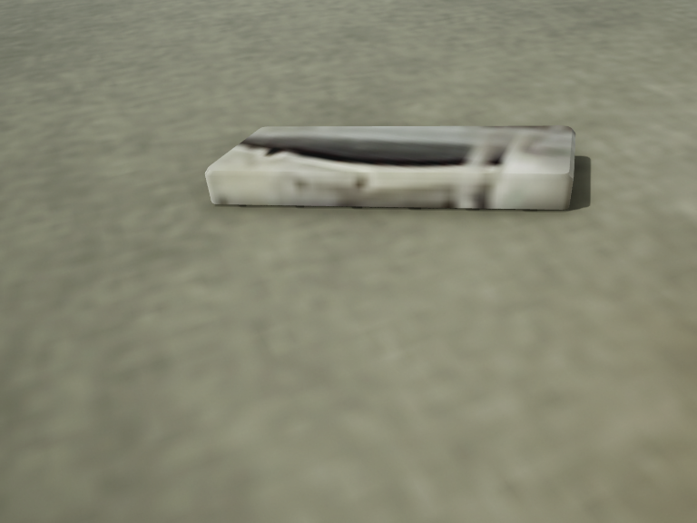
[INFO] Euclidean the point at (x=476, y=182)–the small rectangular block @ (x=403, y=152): 21 mm
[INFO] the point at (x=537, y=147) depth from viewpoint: 170 mm
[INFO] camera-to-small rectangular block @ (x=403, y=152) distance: 172 mm
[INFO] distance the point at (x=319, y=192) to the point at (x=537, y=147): 57 mm
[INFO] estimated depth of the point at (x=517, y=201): 164 mm
